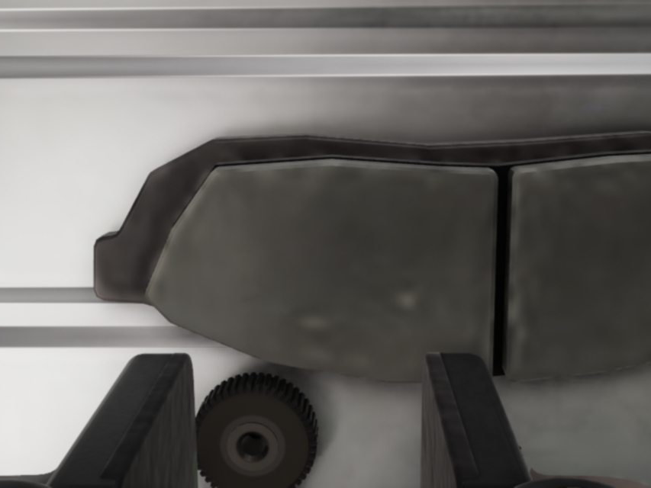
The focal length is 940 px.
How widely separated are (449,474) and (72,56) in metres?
0.098

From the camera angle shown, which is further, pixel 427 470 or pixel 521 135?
pixel 521 135

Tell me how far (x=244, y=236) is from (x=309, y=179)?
0.013m

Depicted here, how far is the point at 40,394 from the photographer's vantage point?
15.9 centimetres

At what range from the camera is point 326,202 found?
0.452ft

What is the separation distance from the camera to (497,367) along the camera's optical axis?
14.7cm

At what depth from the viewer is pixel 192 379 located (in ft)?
0.366

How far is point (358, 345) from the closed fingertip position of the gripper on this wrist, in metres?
0.030

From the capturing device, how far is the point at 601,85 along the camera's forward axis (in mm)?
144

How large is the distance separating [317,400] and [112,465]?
0.262 ft

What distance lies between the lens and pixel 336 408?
157 mm

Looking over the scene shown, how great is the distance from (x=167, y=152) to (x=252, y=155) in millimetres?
15

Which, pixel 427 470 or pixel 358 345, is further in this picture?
pixel 358 345

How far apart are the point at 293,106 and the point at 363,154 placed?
0.046 feet

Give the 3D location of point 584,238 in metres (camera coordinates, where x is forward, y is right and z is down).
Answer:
(0.137, 0.038, -0.001)

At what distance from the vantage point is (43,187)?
5.96 inches

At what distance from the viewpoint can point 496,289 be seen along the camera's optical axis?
144 mm

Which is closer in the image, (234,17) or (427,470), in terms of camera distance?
(427,470)

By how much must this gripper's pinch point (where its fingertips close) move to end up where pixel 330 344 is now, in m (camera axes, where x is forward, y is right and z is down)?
(0.028, 0.003, -0.008)

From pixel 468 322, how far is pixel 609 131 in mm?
38

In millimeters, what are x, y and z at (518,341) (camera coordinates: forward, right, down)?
(141, 29, 15)

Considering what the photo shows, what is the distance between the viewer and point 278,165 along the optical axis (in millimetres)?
138

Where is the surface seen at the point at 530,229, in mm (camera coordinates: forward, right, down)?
(137, 30, -2)

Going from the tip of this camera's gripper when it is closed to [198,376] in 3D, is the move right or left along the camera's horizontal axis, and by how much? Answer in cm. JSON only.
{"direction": "left", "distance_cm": 1.9}

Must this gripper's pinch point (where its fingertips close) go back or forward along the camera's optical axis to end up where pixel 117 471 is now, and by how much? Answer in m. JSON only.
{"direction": "back", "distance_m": 0.035}
